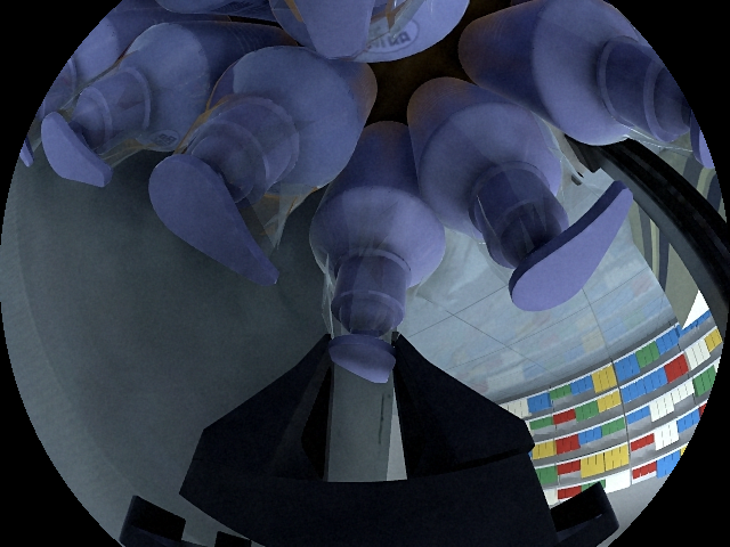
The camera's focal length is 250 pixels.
1. Pick the nearer of the point at x=348, y=165 and the purple pump bottle at x=363, y=284. Tell me briefly.
The purple pump bottle at x=363, y=284 is closer.
2. The point at x=286, y=248 — depth in inches? Tell me briefly.
It's about 6.8 inches away.
3. Tell me how far into the scene the point at x=161, y=399 sits, measured from the camera. I need it in inches. Tell me briefly.
Roughly 3.1 inches.
4. Tell me the distance from the viewpoint to the point at x=110, y=197. I need it in inches. Tell me briefly.
Close to 3.7 inches.
5. Calculate the distance from the purple pump bottle at x=363, y=284 to the point at x=348, y=165. I need it in inches. Tell me briefly.
Looks like 3.4 inches.
